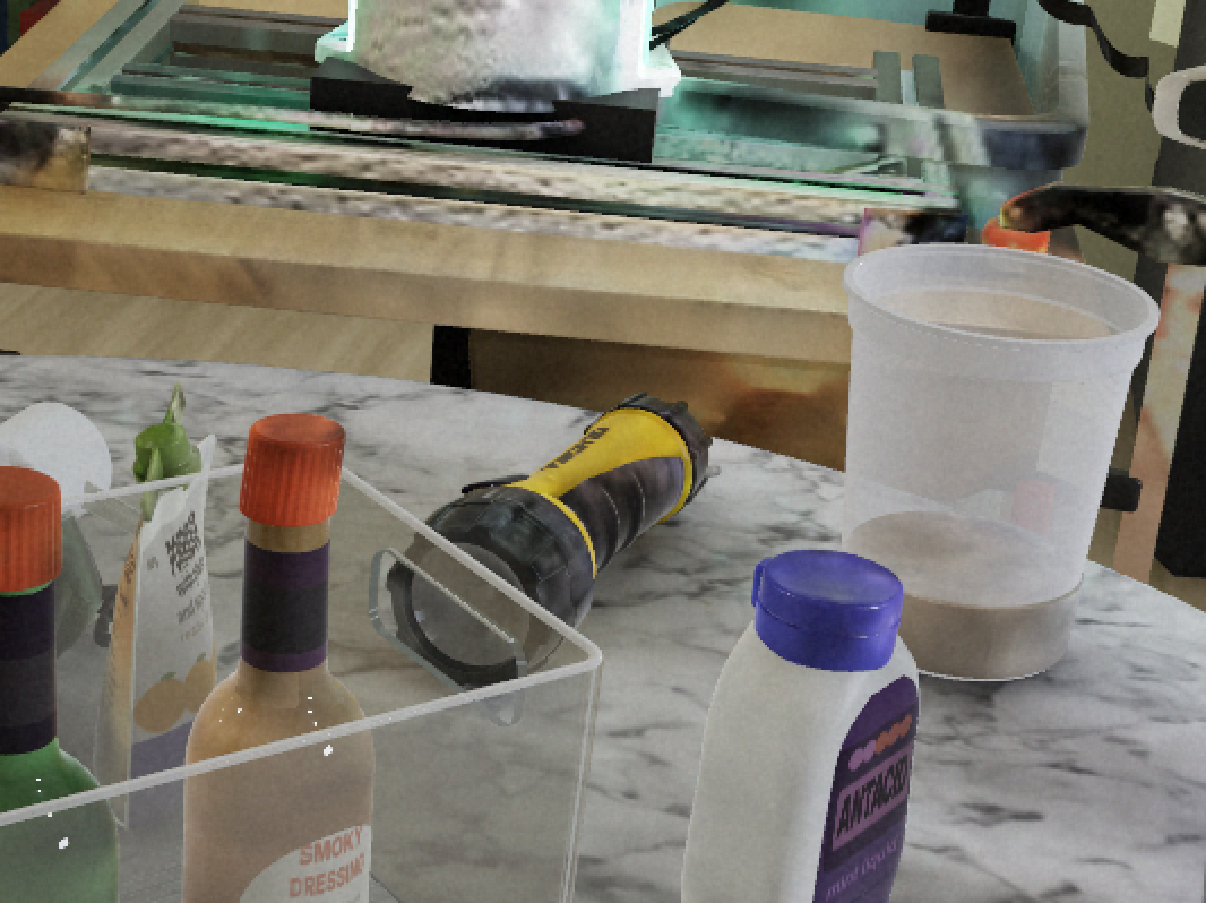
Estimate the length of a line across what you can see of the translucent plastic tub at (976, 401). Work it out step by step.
Actual size ≈ 17.1 cm
Edges: (1001, 247), (1001, 681)
Size in the image = 681 − 247 = 434 px
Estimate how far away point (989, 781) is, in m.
0.837
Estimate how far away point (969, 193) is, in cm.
122.9
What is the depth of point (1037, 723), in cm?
87.9
